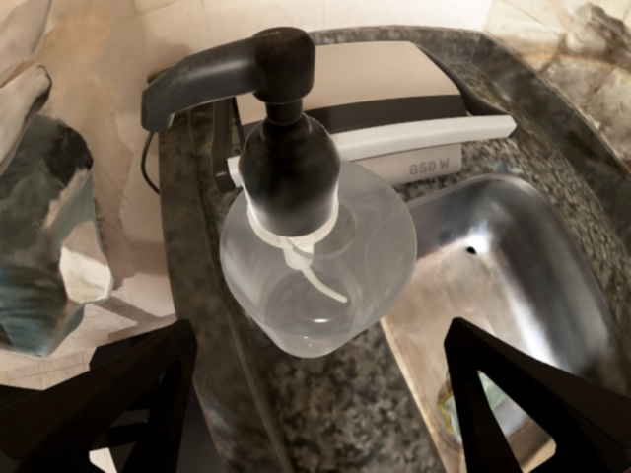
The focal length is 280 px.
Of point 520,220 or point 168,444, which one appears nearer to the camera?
point 168,444

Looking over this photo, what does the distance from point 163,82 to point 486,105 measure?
29.9 centimetres

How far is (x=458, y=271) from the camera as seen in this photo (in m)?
0.410

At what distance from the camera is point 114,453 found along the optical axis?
0.645m

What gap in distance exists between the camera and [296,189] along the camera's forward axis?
69mm

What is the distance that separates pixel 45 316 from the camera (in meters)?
0.302

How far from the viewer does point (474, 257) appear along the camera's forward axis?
1.363 feet

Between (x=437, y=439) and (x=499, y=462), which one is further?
(x=437, y=439)

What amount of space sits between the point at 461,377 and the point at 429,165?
0.247 meters

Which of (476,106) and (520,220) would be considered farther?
(520,220)

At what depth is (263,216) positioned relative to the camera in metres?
0.081

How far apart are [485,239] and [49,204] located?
626mm

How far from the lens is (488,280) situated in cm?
39.9

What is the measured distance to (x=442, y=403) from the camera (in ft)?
1.010

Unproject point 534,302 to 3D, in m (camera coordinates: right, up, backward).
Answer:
(0.344, -0.103, -0.342)

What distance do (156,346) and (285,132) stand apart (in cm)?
6.6

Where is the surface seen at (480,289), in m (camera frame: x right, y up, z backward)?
(0.265, -0.085, -0.395)

